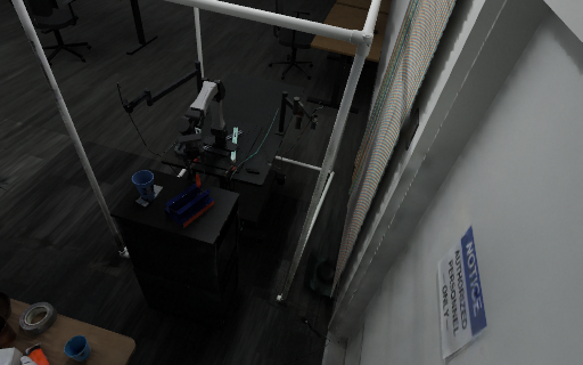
Question: How far away does the small blue cup located at [81, 348] sit from the point where this was shot?
(A) 5.42 metres
(B) 2.70 metres
(C) 1.35 metres
Answer: C

Question: What is the distance between the camera and the point at [582, 22]?
(A) 0.19 metres
(B) 0.41 metres
(C) 1.84 metres
(D) 0.87 metres
Answer: B

Question: Is the blue rack located at [183, 210] further away from the camera than the point at [405, 202]?
(A) Yes
(B) No
Answer: A

Question: Which is the far one, the point at [157, 274] or the point at [256, 202]?
(A) the point at [256, 202]
(B) the point at [157, 274]
Answer: A

